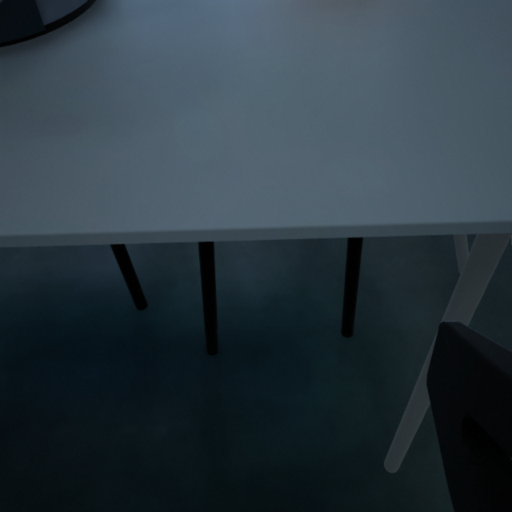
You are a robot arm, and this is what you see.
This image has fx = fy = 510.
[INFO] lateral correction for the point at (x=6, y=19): Left
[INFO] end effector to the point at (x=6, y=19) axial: 15.7 inches
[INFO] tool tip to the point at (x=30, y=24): 17.7 inches
